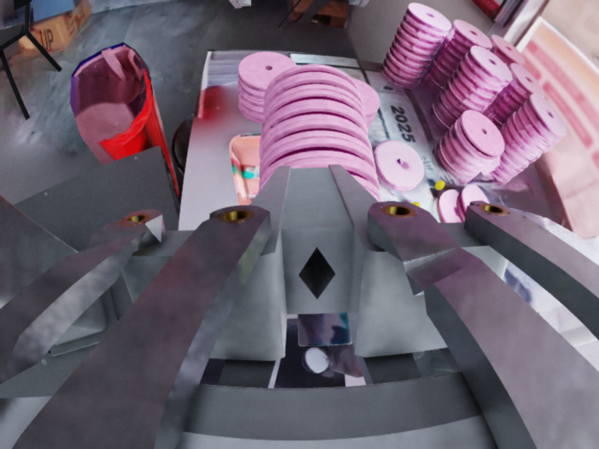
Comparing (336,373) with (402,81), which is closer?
(336,373)

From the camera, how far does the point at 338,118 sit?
0.643ft

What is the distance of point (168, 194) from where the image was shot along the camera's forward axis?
1.841ft

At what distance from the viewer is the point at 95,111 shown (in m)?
0.594

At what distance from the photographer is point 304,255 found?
59mm

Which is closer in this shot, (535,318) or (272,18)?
(535,318)

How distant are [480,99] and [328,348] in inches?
18.16

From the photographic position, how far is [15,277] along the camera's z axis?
22.2 cm

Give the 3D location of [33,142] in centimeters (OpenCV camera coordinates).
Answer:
(-127.1, -39.3, 99.3)

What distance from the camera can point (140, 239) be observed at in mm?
43

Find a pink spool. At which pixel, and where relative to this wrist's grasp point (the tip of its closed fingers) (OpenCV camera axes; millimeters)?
(480,55), offset (295, -269, 267)

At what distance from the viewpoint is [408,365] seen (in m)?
0.051

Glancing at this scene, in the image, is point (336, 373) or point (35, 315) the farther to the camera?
point (336, 373)

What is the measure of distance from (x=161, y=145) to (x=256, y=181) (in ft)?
1.487

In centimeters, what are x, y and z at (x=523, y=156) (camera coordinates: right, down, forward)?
(38.3, -11.7, 40.4)

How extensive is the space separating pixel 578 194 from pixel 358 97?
56.3 centimetres

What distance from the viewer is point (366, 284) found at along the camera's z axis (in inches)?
1.87

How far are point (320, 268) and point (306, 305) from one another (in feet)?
0.037
